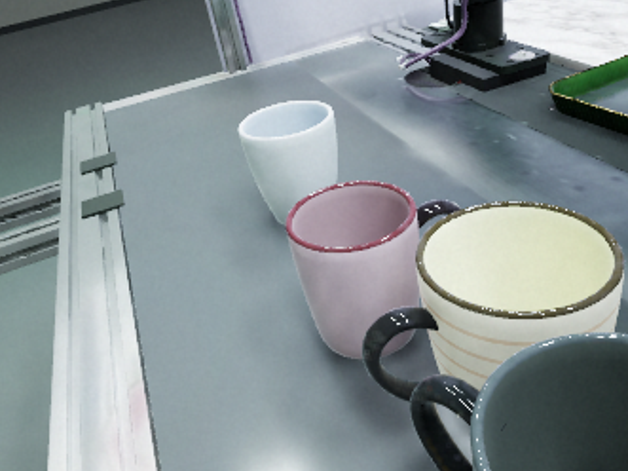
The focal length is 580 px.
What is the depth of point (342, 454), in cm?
30.1
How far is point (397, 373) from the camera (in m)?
0.342
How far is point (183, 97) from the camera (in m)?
0.892
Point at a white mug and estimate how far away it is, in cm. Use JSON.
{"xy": [281, 171], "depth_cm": 46.0}
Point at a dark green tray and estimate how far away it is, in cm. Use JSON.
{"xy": [613, 82], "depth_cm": 63.9}
